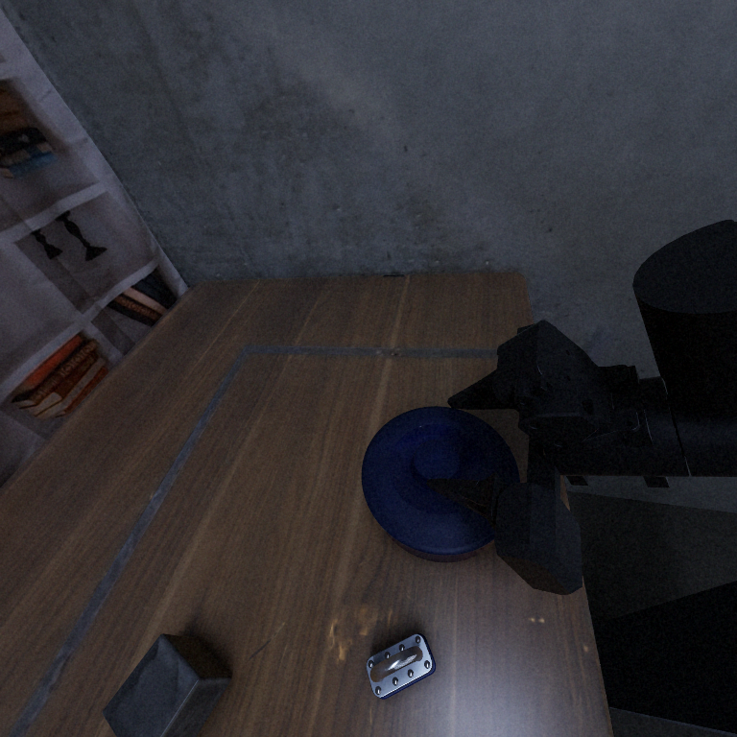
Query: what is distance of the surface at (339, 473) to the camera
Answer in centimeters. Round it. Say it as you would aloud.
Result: Forty centimetres
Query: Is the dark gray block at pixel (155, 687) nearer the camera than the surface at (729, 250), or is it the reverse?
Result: The surface at (729, 250)
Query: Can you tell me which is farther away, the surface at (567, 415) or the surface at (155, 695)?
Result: The surface at (155, 695)
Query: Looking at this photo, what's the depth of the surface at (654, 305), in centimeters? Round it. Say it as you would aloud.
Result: Thirteen centimetres
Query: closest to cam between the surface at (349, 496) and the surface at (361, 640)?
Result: The surface at (361, 640)
